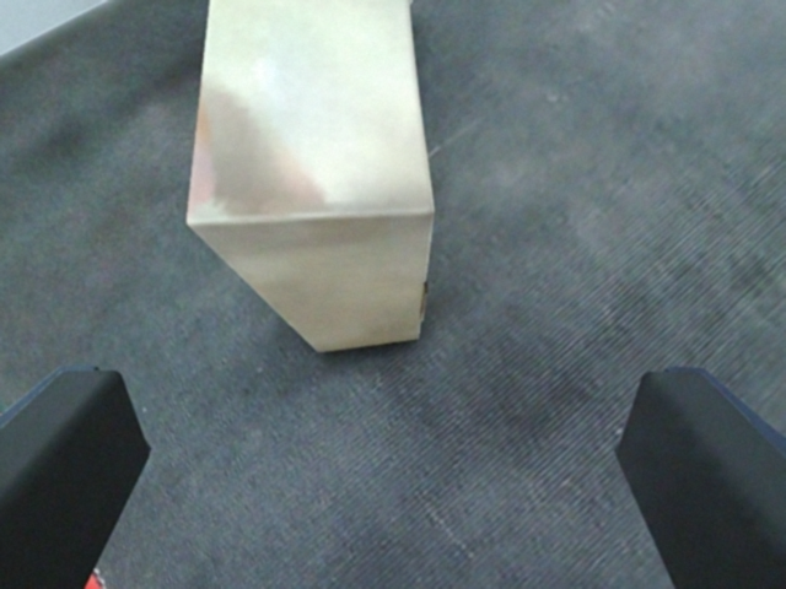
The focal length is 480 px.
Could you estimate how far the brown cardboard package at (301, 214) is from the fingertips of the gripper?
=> 48 millimetres
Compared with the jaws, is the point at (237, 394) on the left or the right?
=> left
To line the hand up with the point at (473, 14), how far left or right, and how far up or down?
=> right by 56 millimetres, up by 60 millimetres
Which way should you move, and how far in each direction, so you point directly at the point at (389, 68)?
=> right by 1 millimetre, up by 50 millimetres
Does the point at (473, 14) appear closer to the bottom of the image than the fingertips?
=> no
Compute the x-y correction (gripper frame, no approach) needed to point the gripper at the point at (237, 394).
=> left by 77 millimetres, down by 105 millimetres
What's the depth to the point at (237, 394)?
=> 243 millimetres
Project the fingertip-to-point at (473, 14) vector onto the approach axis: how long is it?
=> 308 millimetres
